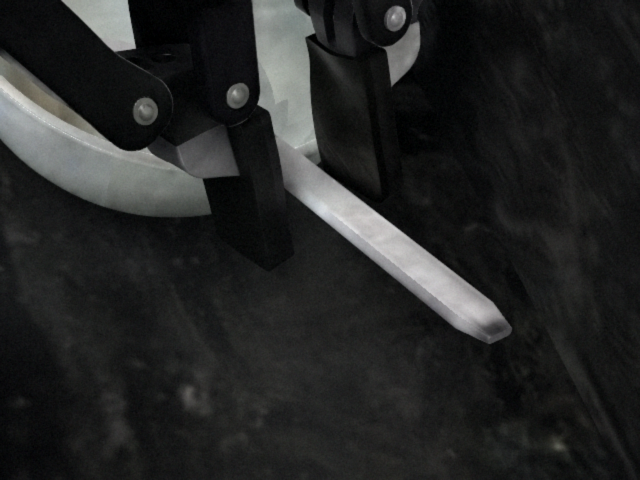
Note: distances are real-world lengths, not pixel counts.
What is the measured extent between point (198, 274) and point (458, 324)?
4.17 inches

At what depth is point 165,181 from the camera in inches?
9.81

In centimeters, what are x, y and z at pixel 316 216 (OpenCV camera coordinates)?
(-0.1, -0.7, 31.9)

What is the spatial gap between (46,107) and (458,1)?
0.437 ft

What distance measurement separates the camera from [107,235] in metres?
0.29

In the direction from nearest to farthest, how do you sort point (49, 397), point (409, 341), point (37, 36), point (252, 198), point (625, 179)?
1. point (37, 36)
2. point (252, 198)
3. point (49, 397)
4. point (625, 179)
5. point (409, 341)

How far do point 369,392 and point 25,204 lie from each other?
0.351 ft

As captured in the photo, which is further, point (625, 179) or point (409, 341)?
point (409, 341)

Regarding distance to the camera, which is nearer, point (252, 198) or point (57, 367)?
point (252, 198)

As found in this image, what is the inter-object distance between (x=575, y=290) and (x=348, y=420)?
0.08m

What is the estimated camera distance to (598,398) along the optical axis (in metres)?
0.31

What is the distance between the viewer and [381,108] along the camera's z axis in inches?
8.88

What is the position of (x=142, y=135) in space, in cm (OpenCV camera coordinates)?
(-3.1, -1.8, 18.8)

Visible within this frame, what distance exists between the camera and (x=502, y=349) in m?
0.32

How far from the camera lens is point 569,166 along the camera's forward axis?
0.30 m

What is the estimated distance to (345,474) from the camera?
276 millimetres

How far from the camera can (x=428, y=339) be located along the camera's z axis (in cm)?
30.9
